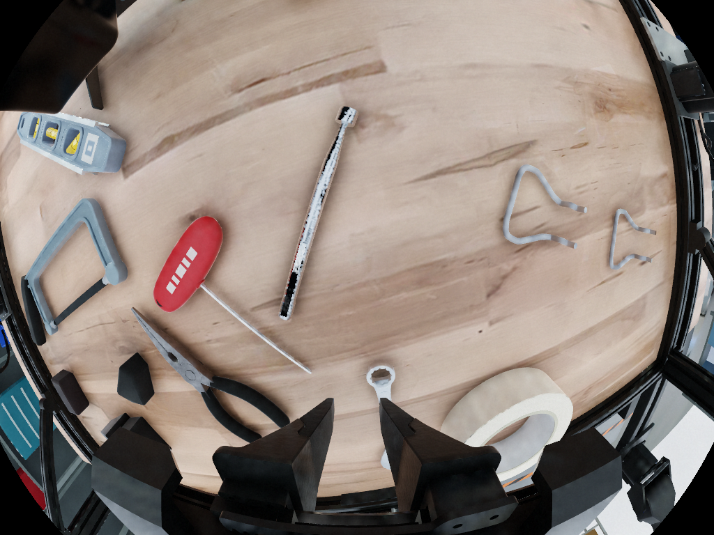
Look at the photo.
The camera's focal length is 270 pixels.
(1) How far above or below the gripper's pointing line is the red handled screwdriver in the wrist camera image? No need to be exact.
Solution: Up: 7 cm
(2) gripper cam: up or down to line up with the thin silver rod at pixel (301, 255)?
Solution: Up
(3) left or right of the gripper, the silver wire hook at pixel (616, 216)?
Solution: Right
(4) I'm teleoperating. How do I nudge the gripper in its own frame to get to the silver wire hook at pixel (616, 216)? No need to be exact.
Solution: Right: 22 cm, up: 11 cm and forward: 3 cm
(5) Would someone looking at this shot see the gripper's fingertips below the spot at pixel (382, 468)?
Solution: No
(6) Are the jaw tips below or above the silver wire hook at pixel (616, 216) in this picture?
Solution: Below
